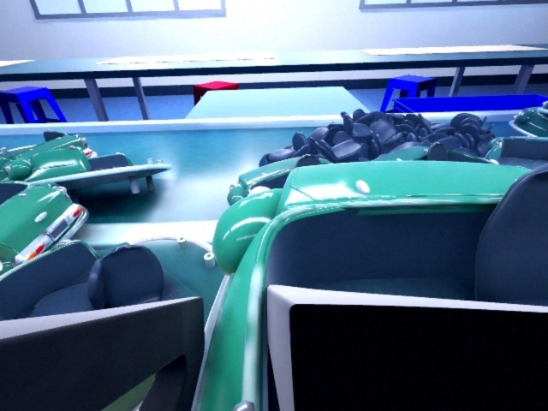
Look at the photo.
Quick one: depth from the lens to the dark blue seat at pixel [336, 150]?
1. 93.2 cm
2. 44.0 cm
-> 2
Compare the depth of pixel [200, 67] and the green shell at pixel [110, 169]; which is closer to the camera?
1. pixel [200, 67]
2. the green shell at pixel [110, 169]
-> 2
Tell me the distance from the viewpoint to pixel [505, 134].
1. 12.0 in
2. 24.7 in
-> 2
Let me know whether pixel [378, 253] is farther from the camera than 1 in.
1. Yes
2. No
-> 1
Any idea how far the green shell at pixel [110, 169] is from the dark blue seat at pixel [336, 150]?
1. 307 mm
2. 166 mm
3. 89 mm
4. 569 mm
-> 1
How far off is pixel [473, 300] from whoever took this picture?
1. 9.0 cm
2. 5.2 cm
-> 1
